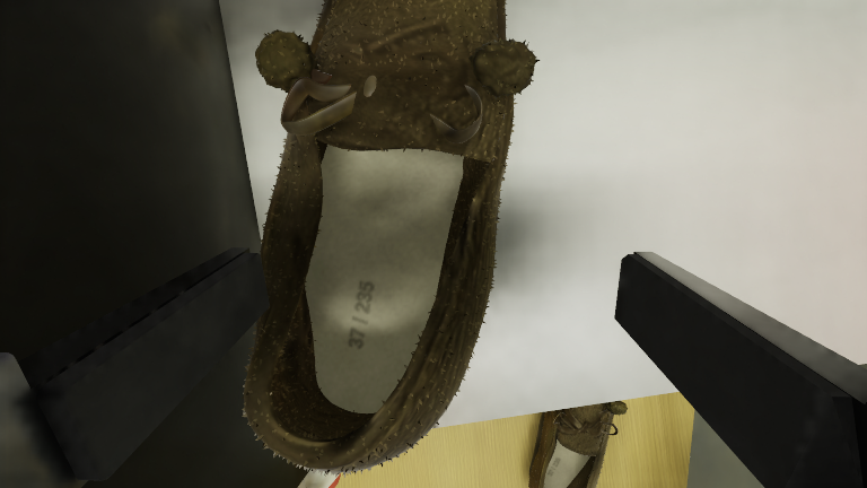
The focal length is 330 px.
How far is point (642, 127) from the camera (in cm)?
16.9
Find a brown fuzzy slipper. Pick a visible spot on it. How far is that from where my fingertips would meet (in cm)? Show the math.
Where the fingertips would meet: at (439, 282), depth ≈ 7.7 cm
Brown fuzzy slipper: at (376, 324), depth ≈ 15.2 cm
Ahead = object depth - fingertip depth = 15.2 - 7.7 = 7.5 cm
Right of the fingertips ≈ -2.7 cm
Down from the fingertips ≈ 2.8 cm
Distance = sqrt(ahead^2 + right^2 + down^2) = sqrt(7.5^2 + (-2.7)^2 + 2.8^2) = 8.4 cm
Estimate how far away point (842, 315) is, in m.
0.157
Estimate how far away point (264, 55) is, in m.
0.104
